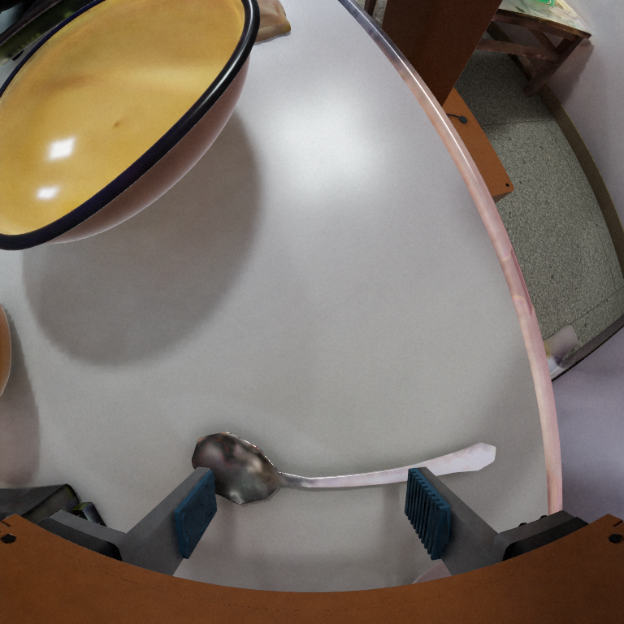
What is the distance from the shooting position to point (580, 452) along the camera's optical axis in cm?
45.8

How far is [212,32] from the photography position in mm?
136

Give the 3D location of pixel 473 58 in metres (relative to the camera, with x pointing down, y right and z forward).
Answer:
(-1.236, 0.788, 1.015)

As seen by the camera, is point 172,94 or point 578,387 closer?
point 172,94

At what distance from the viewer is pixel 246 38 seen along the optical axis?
9.2 cm

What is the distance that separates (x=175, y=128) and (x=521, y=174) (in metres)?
1.355

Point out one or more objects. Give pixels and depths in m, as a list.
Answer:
- metal spoon (242,483): 0.157 m

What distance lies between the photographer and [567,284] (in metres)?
0.951

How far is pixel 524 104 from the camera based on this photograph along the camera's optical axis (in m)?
1.002

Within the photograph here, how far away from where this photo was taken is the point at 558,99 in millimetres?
914

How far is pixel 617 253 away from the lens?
3.138 feet

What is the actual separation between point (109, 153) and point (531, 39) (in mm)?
1863

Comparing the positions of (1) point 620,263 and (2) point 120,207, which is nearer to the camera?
(2) point 120,207

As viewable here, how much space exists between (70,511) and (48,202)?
0.692ft

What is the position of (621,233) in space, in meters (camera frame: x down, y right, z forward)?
(-0.362, 1.432, 0.891)

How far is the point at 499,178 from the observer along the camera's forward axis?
2.330 ft

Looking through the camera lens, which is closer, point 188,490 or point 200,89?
point 188,490

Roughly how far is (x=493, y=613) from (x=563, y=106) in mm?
1806
